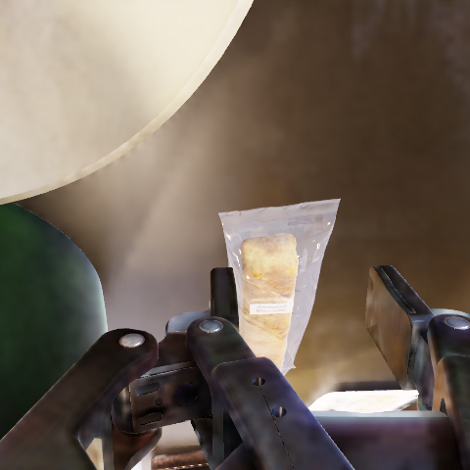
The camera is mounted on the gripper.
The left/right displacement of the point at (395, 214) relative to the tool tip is 54 mm to the right.
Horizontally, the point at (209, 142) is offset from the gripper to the left.
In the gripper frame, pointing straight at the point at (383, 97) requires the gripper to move up.
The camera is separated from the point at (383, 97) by 182 mm.
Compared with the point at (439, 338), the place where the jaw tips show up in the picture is higher.
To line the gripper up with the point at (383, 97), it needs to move 30 mm to the right.
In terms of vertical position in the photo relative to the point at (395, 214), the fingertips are further down.
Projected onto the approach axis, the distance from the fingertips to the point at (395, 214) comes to 67 mm.
